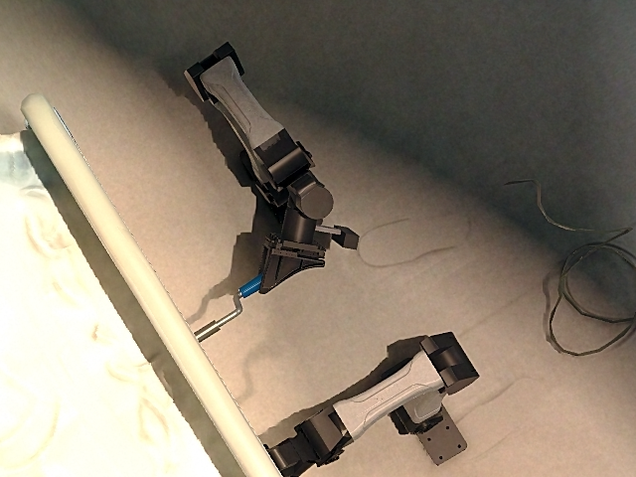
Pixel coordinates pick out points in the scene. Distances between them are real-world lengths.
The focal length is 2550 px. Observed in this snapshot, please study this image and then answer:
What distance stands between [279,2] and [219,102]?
1.366 ft

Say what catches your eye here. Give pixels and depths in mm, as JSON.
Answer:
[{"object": "hospital bed", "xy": [132, 258], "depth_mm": 3936}, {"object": "bed crank", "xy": [208, 330], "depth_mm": 4321}]

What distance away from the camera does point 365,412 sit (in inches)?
167.08

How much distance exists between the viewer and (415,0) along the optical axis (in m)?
4.87

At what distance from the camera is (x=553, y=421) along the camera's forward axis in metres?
4.69

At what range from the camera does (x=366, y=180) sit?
4.80m

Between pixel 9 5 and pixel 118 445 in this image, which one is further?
pixel 9 5

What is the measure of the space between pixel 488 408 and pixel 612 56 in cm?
71.7

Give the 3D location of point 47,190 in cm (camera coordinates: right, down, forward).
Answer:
(-44.4, -7.9, 417.0)

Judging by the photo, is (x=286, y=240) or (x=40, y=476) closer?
(x=40, y=476)

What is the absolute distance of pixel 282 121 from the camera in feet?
15.87

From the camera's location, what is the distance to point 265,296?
4.77 meters

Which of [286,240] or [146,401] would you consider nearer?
[146,401]

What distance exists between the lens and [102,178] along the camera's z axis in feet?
15.85

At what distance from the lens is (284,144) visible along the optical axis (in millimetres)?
4381

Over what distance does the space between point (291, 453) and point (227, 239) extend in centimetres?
66.7

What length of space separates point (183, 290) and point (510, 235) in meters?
0.62

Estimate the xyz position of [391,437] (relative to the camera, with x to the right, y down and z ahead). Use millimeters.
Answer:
(135, 368, 4697)
